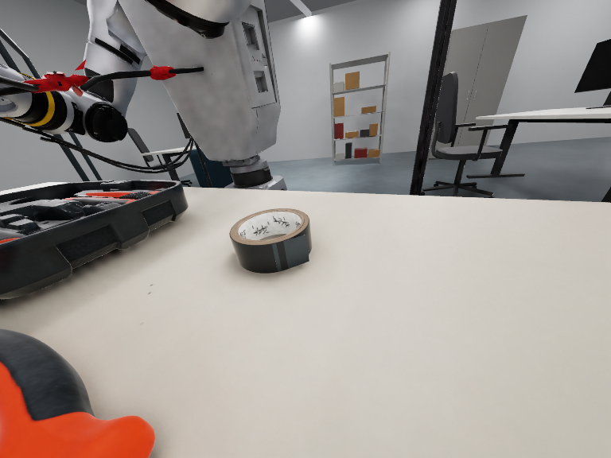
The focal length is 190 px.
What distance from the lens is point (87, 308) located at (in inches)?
3.66

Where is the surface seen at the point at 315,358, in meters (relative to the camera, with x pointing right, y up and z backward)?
(0.003, -0.042, -0.062)

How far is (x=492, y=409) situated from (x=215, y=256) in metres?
0.130

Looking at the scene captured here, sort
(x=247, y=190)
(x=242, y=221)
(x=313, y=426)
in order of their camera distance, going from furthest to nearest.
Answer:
(x=247, y=190) → (x=242, y=221) → (x=313, y=426)

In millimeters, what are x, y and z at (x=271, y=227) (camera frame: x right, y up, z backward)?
(-24, 1, -135)

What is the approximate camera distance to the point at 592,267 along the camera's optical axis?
8.4 cm

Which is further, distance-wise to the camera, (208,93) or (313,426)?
(208,93)

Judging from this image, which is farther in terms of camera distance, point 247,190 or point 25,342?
point 247,190

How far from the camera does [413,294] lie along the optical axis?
8.1cm

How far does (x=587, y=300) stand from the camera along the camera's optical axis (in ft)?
0.231

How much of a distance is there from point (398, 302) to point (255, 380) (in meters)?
0.059

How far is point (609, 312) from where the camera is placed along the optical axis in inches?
2.59

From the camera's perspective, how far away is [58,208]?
0.166 meters

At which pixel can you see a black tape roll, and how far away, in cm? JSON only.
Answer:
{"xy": [257, 223], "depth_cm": 12.9}

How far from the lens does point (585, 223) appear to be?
113mm

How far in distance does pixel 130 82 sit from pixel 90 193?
10.99 inches

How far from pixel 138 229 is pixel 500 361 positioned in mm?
202

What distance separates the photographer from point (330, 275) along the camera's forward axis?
9.6 cm
